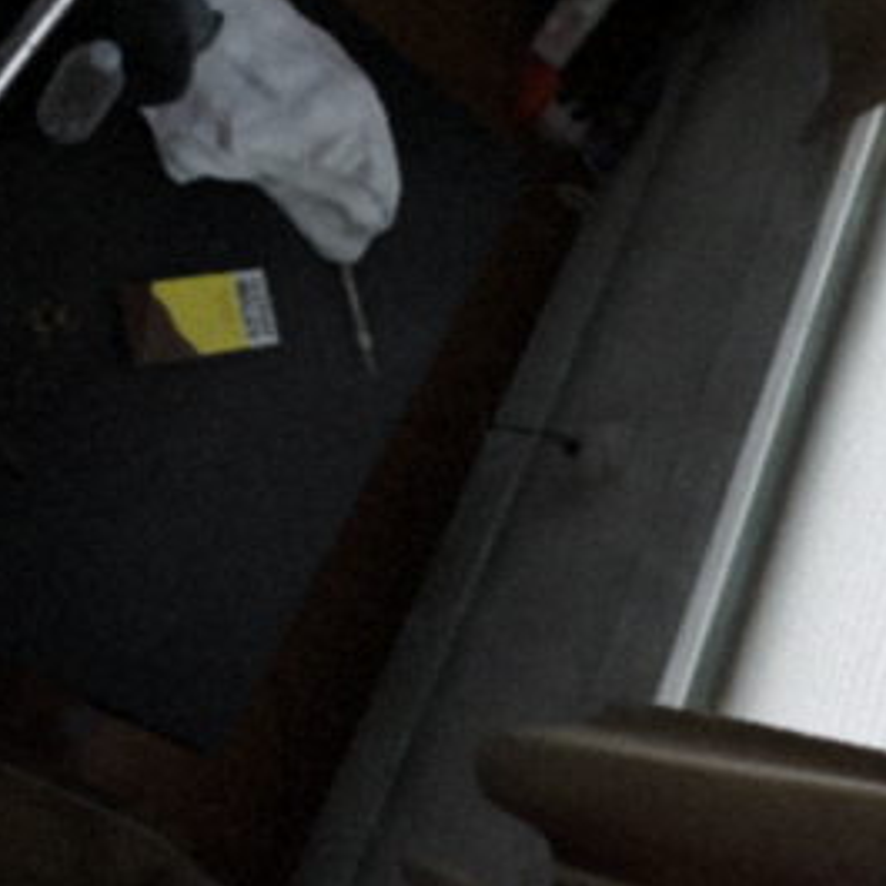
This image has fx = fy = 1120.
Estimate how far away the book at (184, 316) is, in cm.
130.9
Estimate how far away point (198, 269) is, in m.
1.324
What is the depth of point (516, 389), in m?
2.079
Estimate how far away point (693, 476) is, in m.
1.441
